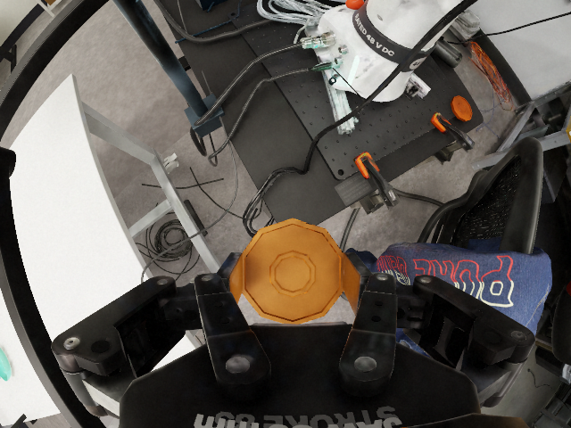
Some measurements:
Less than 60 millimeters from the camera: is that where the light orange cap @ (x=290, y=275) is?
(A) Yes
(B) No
B

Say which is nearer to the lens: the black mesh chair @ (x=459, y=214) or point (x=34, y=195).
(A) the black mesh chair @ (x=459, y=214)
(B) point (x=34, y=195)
B

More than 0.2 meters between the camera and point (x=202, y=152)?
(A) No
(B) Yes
B

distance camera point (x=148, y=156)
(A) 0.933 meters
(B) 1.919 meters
A

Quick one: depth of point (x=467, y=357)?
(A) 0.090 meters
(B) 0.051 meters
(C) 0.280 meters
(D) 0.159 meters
B

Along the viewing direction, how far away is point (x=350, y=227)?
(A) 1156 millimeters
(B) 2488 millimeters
A

